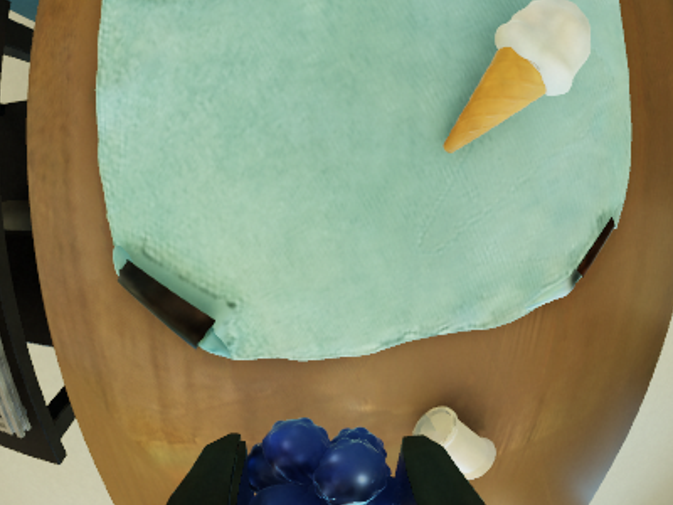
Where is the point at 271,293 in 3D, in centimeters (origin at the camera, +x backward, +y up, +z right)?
(-17.0, -1.9, -2.9)

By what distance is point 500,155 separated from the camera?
0.167 meters

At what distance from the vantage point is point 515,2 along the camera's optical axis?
0.481ft

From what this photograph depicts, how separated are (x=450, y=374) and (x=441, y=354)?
0.016 metres

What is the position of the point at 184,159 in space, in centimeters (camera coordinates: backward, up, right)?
(-14.9, 3.9, -6.6)

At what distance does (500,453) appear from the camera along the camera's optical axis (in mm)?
228

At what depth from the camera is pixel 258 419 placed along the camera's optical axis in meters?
0.192

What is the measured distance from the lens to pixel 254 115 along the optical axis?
5.83 inches

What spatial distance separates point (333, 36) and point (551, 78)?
0.312 feet

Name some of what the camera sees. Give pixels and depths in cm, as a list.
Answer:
- blue bumpy toy [312, 478]: 9.0 cm
- cloth [275, 24]: 13.8 cm
- ice cream cone [554, 47]: 11.6 cm

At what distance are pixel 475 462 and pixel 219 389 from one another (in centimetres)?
15.1

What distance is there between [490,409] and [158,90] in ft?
0.837

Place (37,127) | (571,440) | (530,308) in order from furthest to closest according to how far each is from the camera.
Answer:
(571,440)
(530,308)
(37,127)

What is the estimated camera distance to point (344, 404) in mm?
195

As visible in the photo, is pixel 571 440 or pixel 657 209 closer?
pixel 657 209

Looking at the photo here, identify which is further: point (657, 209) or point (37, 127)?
point (657, 209)

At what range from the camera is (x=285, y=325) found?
0.574 ft

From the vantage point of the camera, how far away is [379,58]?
0.148m
